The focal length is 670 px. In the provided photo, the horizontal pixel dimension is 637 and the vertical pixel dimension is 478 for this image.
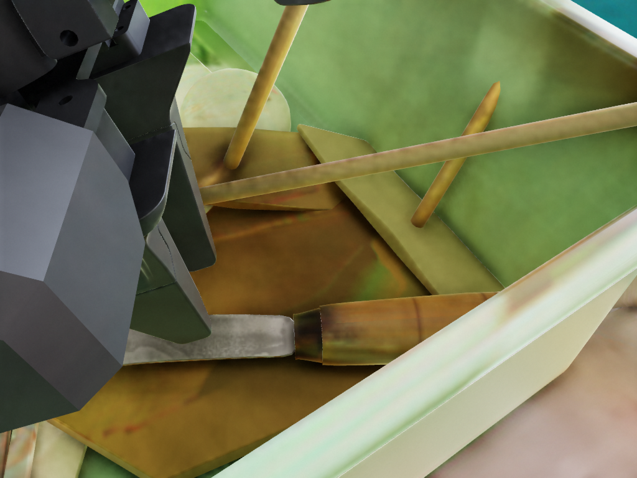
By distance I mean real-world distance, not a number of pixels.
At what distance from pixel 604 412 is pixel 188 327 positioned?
15.2cm

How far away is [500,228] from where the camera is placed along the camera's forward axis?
251mm

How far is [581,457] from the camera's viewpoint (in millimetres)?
230

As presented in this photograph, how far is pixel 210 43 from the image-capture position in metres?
0.37

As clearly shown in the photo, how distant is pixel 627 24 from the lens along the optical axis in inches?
12.40

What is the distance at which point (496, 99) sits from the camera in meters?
0.23

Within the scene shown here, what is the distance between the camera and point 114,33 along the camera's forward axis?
180 mm

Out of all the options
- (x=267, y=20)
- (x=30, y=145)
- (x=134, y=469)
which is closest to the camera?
(x=30, y=145)

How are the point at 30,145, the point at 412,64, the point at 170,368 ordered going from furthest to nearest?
the point at 412,64, the point at 170,368, the point at 30,145

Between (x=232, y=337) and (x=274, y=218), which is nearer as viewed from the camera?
(x=232, y=337)

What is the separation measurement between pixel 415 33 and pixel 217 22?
168 mm

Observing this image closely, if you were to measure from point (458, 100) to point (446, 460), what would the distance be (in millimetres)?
124

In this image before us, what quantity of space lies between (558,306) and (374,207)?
148mm

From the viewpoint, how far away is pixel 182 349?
0.23 meters

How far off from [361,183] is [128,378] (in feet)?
0.39

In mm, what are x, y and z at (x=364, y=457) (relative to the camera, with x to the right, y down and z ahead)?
(7, 35, 107)

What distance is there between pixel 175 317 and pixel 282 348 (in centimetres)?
5.2

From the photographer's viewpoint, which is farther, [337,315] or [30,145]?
[337,315]

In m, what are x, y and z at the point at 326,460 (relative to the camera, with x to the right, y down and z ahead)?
(0.001, 0.034, 0.105)

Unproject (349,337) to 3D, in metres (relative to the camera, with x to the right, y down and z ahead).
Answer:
(0.010, 0.032, 0.220)

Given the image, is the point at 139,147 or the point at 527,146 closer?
the point at 139,147

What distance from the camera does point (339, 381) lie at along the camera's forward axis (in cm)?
23.0

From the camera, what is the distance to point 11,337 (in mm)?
81
